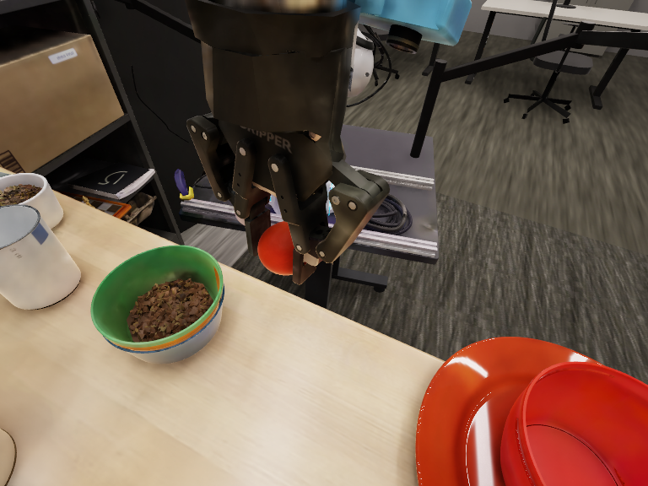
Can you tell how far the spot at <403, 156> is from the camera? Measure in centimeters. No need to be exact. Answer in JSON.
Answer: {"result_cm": 102}
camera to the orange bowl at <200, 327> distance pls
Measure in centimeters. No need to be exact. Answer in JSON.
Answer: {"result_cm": 31}
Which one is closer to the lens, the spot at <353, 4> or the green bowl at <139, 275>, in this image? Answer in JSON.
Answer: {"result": "spot at <353, 4>"}
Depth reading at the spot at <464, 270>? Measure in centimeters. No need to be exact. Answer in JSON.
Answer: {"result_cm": 175}
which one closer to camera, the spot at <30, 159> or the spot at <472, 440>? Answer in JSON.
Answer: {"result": "spot at <472, 440>"}
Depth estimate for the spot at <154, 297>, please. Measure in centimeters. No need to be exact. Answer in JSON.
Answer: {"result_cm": 37}
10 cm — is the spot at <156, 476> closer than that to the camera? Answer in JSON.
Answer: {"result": false}
